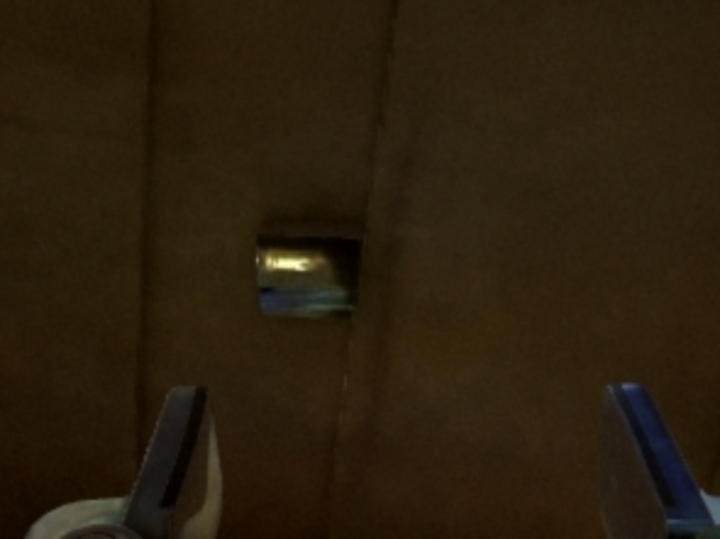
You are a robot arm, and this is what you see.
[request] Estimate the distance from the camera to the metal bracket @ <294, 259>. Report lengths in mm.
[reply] 434
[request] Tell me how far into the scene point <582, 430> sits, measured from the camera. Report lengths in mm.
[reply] 485
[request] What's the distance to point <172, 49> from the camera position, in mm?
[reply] 419
